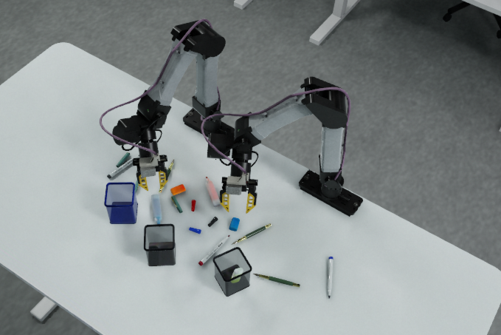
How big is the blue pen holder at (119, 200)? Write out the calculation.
True size ≈ 12.8 cm
Opposite edges: (121, 181), (121, 224)
Size in the image = 224 - 181 = 43 px
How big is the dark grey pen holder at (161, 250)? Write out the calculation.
True size ≈ 12.5 cm
Opposite edges: (158, 224), (160, 266)
Size in the image = sqrt((160 - 158)^2 + (266 - 224)^2) = 42 px
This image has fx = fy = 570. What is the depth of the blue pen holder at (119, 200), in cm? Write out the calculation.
Distance from the camera = focal length * true size / size in the image = 570 * 12.8 / 43 = 169.7 cm
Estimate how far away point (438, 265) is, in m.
1.660
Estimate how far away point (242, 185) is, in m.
1.529
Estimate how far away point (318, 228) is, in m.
1.713
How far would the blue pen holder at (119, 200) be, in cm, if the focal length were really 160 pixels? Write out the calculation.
Distance from the camera = focal length * true size / size in the image = 160 * 12.8 / 43 = 47.6 cm
